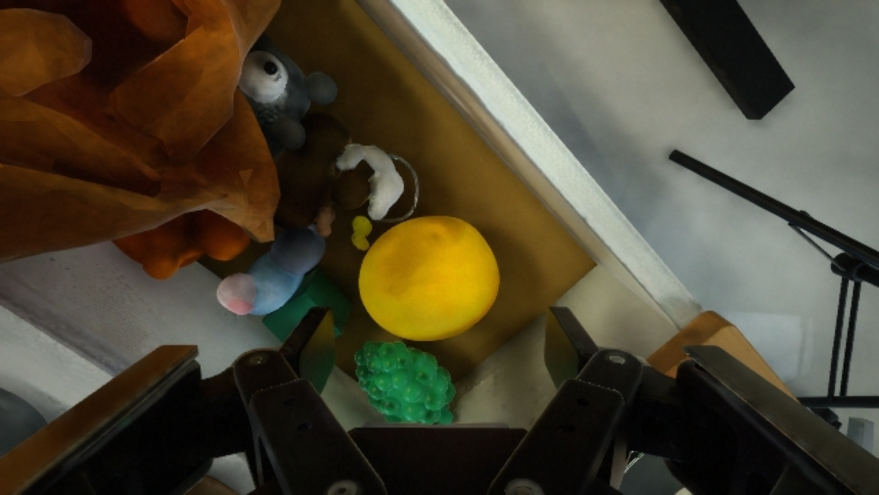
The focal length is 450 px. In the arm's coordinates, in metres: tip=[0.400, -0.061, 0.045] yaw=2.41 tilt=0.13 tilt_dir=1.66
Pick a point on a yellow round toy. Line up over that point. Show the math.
Yellow round toy: pixel (441, 282)
Going straight down, the gripper lands at: (433, 292)
Offset right in the picture: about 0.003 m
Offset up in the picture: about 0.004 m
Picture right, in the arm's axes = (cos(yaw), sin(yaw)) = (cos(2.41), sin(2.41)) = (-0.744, 0.668)
Picture up, in the arm's axes = (-sin(yaw), cos(yaw)) = (-0.668, -0.744)
Move = offset right * picture right + offset up * picture up = 0.003 * (-0.744, 0.668) + 0.004 * (-0.668, -0.744) = (-0.005, -0.001) m
Target = tip + move = (0.400, -0.061) + (-0.005, -0.001) = (0.395, -0.062) m
Length of the move = sqrt((-0.005)^2 + (-0.001)^2) = 0.005 m
Lined up to begin with (within 0.02 m)? 0.005 < 0.02, so yes
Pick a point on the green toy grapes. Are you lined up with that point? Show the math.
Green toy grapes: pixel (394, 395)
Going straight down, the gripper lands at: (433, 292)
Offset right in the picture: about -0.019 m
Offset up in the picture: about -0.068 m
Picture right, in the arm's axes = (cos(yaw), sin(yaw)) = (cos(2.41), sin(2.41)) = (-0.744, 0.668)
Picture up, in the arm's axes = (-sin(yaw), cos(yaw)) = (-0.668, -0.744)
Move = offset right * picture right + offset up * picture up = -0.019 * (-0.744, 0.668) + (-0.068) * (-0.668, -0.744) = (0.060, 0.038) m
Target = tip + move = (0.400, -0.061) + (0.060, 0.038) = (0.460, -0.023) m
Length of the move = sqrt(0.060^2 + 0.038^2) = 0.071 m
Lined up (within 0.02 m)? 0.071 >= 0.02, so no
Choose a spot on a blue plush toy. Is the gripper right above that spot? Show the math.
Blue plush toy: pixel (252, 288)
Going straight down, the gripper lands at: (433, 292)
Offset right in the picture: about -0.079 m
Offset up in the picture: about -0.001 m
Picture right, in the arm's axes = (cos(yaw), sin(yaw)) = (cos(2.41), sin(2.41)) = (-0.744, 0.668)
Picture up, in the arm's axes = (-sin(yaw), cos(yaw)) = (-0.668, -0.744)
Move = offset right * picture right + offset up * picture up = -0.079 * (-0.744, 0.668) + (-0.001) * (-0.668, -0.744) = (0.059, -0.052) m
Target = tip + move = (0.400, -0.061) + (0.059, -0.052) = (0.459, -0.113) m
Length of the move = sqrt(0.059^2 + (-0.052)^2) = 0.079 m
Lined up (within 0.02 m)? 0.079 >= 0.02, so no
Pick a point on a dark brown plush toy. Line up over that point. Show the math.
Dark brown plush toy: pixel (302, 201)
Going straight down, the gripper lands at: (433, 292)
Offset right in the picture: about -0.054 m
Offset up in the picture: about 0.036 m
Picture right, in the arm's axes = (cos(yaw), sin(yaw)) = (cos(2.41), sin(2.41)) = (-0.744, 0.668)
Picture up, in the arm's axes = (-sin(yaw), cos(yaw)) = (-0.668, -0.744)
Move = offset right * picture right + offset up * picture up = -0.054 * (-0.744, 0.668) + 0.036 * (-0.668, -0.744) = (0.016, -0.063) m
Target = tip + move = (0.400, -0.061) + (0.016, -0.063) = (0.416, -0.124) m
Length of the move = sqrt(0.016^2 + (-0.063)^2) = 0.065 m
Lined up to begin with (within 0.02 m)? 0.065 >= 0.02, so no
